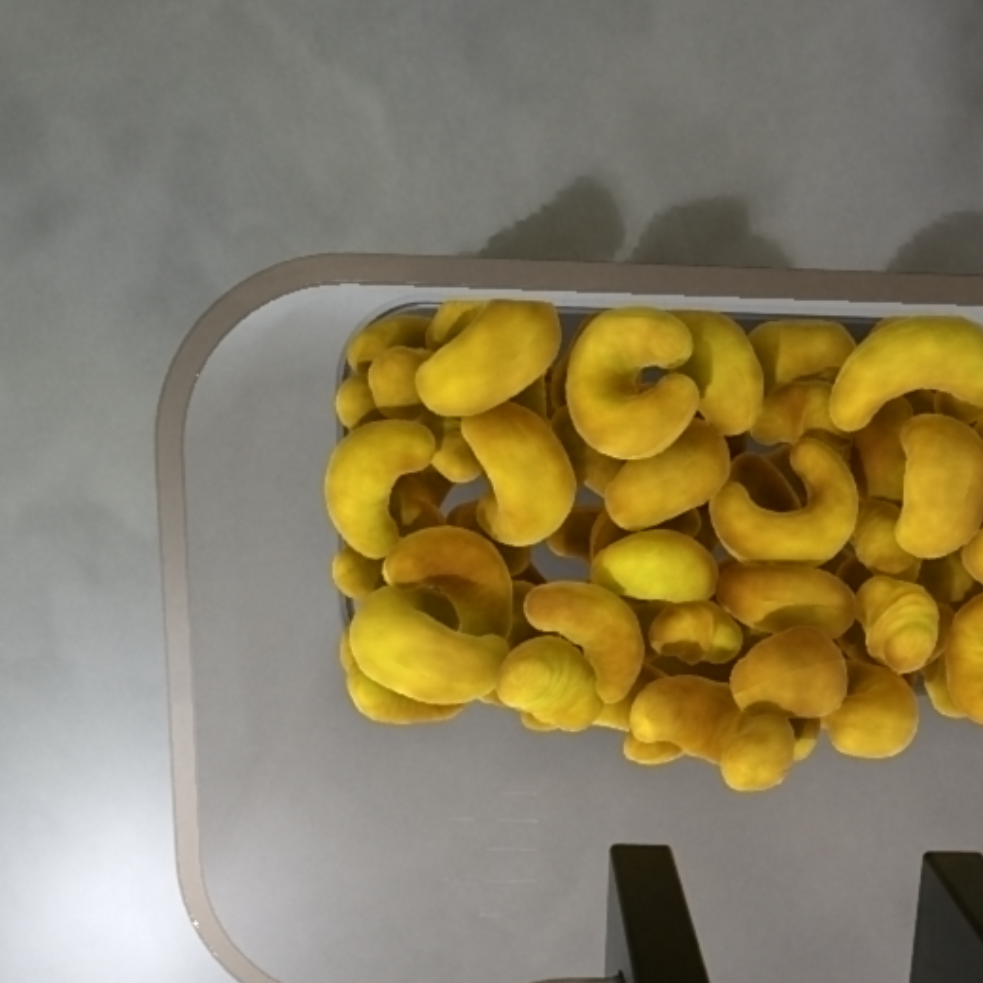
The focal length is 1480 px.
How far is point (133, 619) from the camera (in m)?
0.34
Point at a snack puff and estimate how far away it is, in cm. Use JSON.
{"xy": [949, 371], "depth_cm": 28.9}
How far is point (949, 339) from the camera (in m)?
0.29
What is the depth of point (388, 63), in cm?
30.9
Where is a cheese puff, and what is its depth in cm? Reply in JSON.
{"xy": [796, 668], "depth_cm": 28.5}
